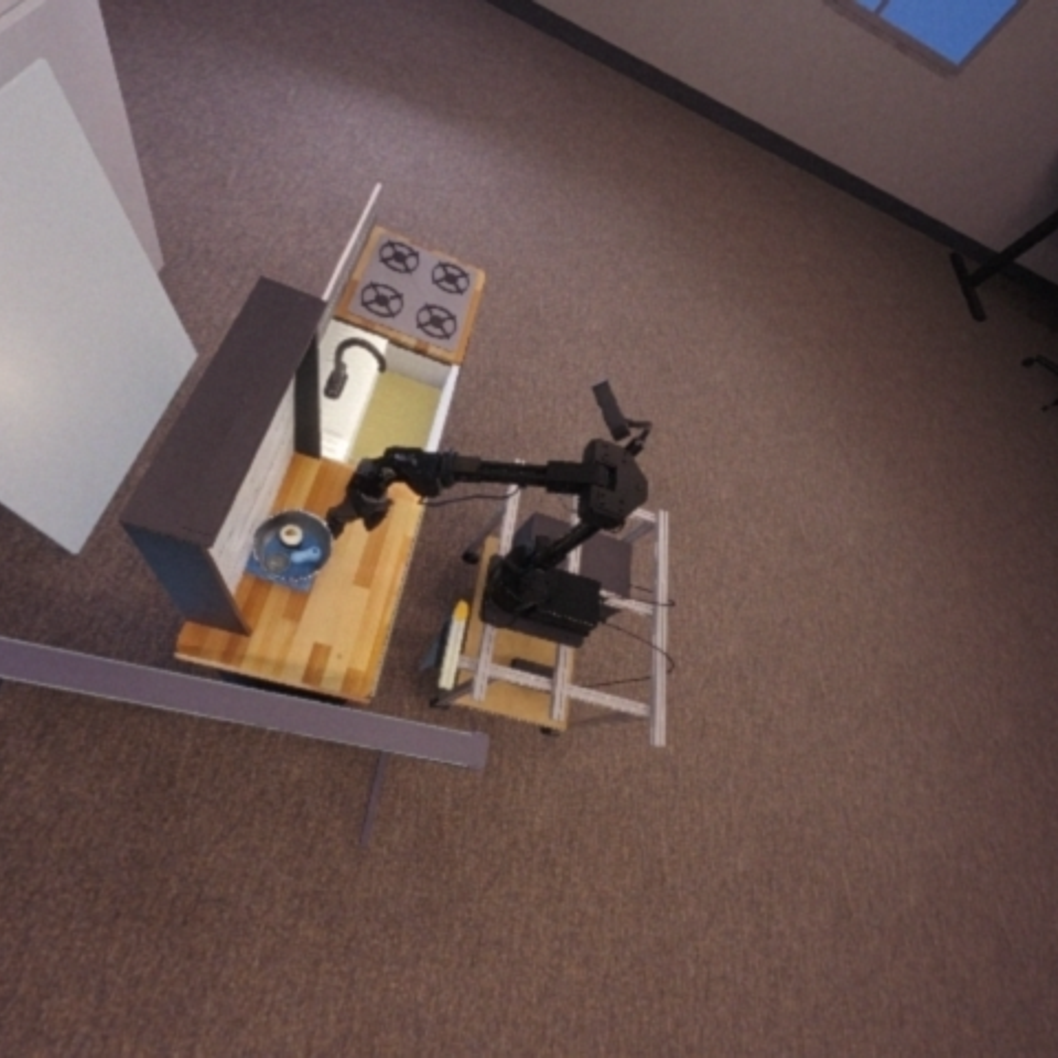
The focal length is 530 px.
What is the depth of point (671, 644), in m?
1.644
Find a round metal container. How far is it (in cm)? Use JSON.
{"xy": [294, 519], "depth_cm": 85.3}
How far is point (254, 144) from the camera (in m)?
1.968
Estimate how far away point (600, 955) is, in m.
1.233
